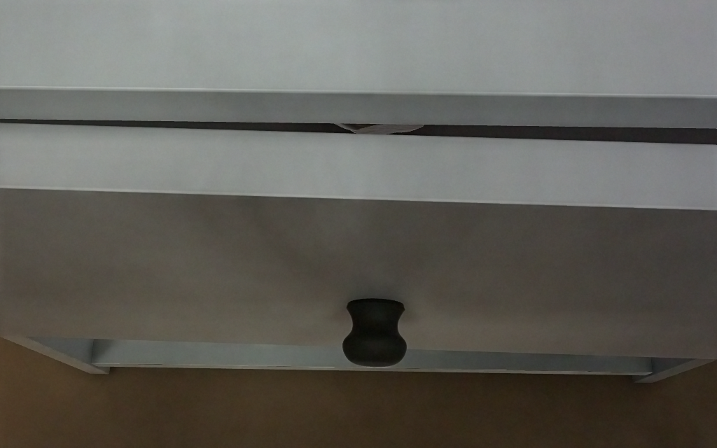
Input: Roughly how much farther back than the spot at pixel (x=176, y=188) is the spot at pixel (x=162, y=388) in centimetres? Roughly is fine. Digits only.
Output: 42
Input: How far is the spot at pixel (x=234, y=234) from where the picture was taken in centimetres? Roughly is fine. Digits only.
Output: 20
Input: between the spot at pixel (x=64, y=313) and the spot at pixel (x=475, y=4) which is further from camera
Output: spot at pixel (x=64, y=313)
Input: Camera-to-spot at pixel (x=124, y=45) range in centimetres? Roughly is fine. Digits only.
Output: 16
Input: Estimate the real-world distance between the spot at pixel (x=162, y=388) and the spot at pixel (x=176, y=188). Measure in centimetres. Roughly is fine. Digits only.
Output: 46
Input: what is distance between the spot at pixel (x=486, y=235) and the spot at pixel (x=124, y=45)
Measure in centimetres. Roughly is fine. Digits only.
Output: 9
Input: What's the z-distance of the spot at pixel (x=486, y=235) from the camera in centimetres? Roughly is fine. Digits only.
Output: 19
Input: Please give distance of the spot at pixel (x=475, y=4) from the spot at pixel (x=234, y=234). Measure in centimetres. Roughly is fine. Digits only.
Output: 8
